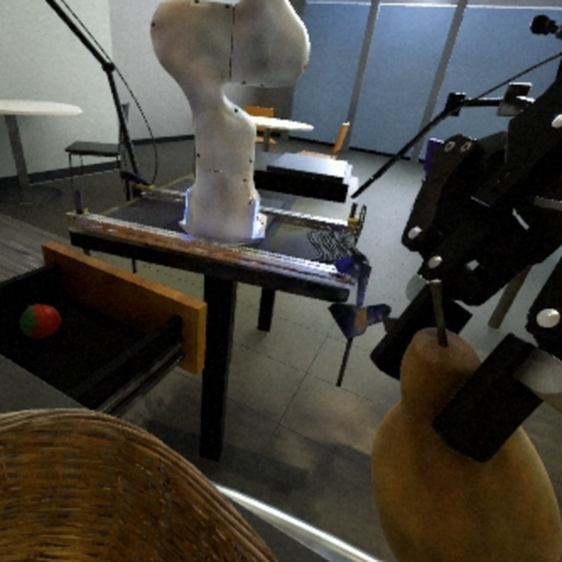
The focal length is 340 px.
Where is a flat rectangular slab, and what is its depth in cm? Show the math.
Location: (286, 164)
Opposite edges: (273, 161), (345, 172)
Span in pixels = √((345 - 273)² + (172 - 161)²) = 73 px
Real span ≈ 23.7 cm
Depth = focal length × real span / span in pixels = 340 × 23.7 / 73 = 110.4 cm
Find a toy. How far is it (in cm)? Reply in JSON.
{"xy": [34, 328], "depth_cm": 44.1}
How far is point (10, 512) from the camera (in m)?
0.159
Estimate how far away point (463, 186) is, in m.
0.148
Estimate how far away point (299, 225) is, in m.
0.842
